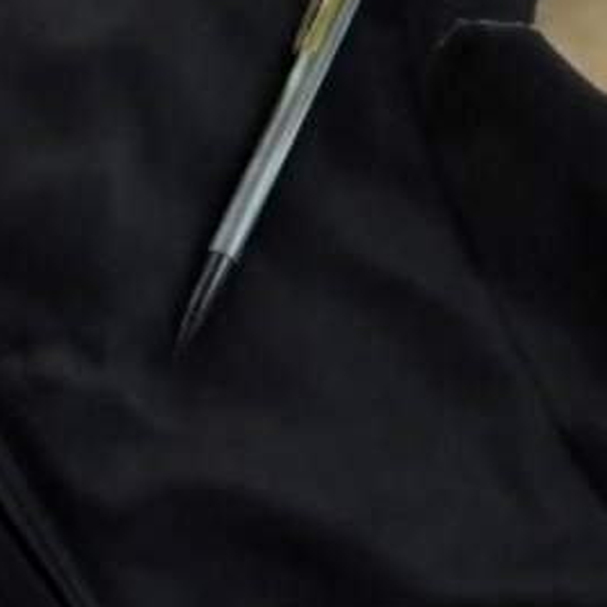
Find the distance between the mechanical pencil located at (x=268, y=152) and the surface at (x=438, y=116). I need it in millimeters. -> About 55 millimeters.
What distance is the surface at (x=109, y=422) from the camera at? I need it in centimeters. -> About 14.8 centimeters.
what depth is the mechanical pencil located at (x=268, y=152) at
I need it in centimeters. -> About 18.3 centimeters.
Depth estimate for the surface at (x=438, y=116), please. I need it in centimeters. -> About 20.4 centimeters.
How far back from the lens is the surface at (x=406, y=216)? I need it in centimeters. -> About 19.9 centimeters.
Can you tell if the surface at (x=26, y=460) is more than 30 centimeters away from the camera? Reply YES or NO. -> NO.
